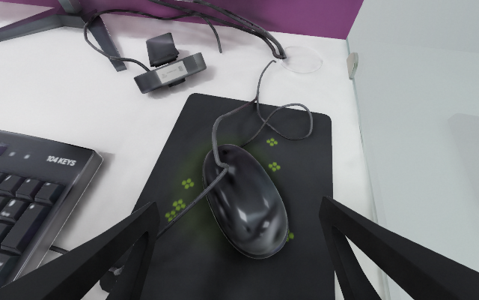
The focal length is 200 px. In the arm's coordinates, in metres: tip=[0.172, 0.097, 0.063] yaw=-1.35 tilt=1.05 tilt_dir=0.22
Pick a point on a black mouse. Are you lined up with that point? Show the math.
Black mouse: at (263, 228)
Spot straight below the gripper: (239, 226)
Offset right in the picture ~ 0.018 m
Offset up in the picture ~ -0.002 m
Picture right, in the arm's axes = (cos(yaw), sin(yaw)) = (cos(-1.35), sin(-1.35)) = (0.219, -0.976)
Picture up, in the arm's axes = (-sin(yaw), cos(yaw)) = (0.976, 0.219)
Move = offset right * picture right + offset up * picture up = 0.018 * (0.219, -0.976) + (-0.002) * (0.976, 0.219) = (0.002, -0.018) m
Target = tip + move = (0.172, 0.097) + (0.002, -0.018) = (0.174, 0.079) m
Length of the move = sqrt(0.002**2 + (-0.018)**2) = 0.018 m
Lined up (within 0.02 m)? 0.018 < 0.02, so yes
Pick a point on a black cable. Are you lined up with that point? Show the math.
Black cable: at (110, 57)
Spot straight below the gripper: (239, 226)
Offset right in the picture ~ -0.167 m
Offset up in the picture ~ 0.218 m
Picture right, in the arm's axes = (cos(yaw), sin(yaw)) = (cos(-1.35), sin(-1.35)) = (0.219, -0.976)
Picture up, in the arm's axes = (-sin(yaw), cos(yaw)) = (0.976, 0.219)
Move = offset right * picture right + offset up * picture up = -0.167 * (0.219, -0.976) + 0.218 * (0.976, 0.219) = (0.176, 0.211) m
Target = tip + move = (0.172, 0.097) + (0.176, 0.211) = (0.348, 0.308) m
Length of the move = sqrt(0.176**2 + 0.211**2) = 0.275 m
Lined up (within 0.02 m)? 0.275 >= 0.02, so no
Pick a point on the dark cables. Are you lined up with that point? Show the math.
Dark cables: at (167, 5)
Spot straight below the gripper: (239, 226)
Offset right in the picture ~ -0.108 m
Offset up in the picture ~ 0.335 m
Picture right, in the arm's axes = (cos(yaw), sin(yaw)) = (cos(-1.35), sin(-1.35)) = (0.219, -0.976)
Picture up, in the arm's axes = (-sin(yaw), cos(yaw)) = (0.976, 0.219)
Move = offset right * picture right + offset up * picture up = -0.108 * (0.219, -0.976) + 0.335 * (0.976, 0.219) = (0.303, 0.179) m
Target = tip + move = (0.172, 0.097) + (0.303, 0.179) = (0.475, 0.276) m
Length of the move = sqrt(0.303**2 + 0.179**2) = 0.352 m
Lined up (within 0.02 m)? 0.352 >= 0.02, so no
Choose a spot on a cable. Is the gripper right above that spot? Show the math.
Cable: at (213, 184)
Spot straight below the gripper: (239, 226)
Offset right in the picture ~ -0.019 m
Offset up in the picture ~ 0.027 m
Picture right, in the arm's axes = (cos(yaw), sin(yaw)) = (cos(-1.35), sin(-1.35)) = (0.219, -0.976)
Picture up, in the arm's axes = (-sin(yaw), cos(yaw)) = (0.976, 0.219)
Move = offset right * picture right + offset up * picture up = -0.019 * (0.219, -0.976) + 0.027 * (0.976, 0.219) = (0.022, 0.024) m
Target = tip + move = (0.172, 0.097) + (0.022, 0.024) = (0.194, 0.121) m
Length of the move = sqrt(0.022**2 + 0.024**2) = 0.033 m
Lined up (within 0.02 m)? 0.033 >= 0.02, so no
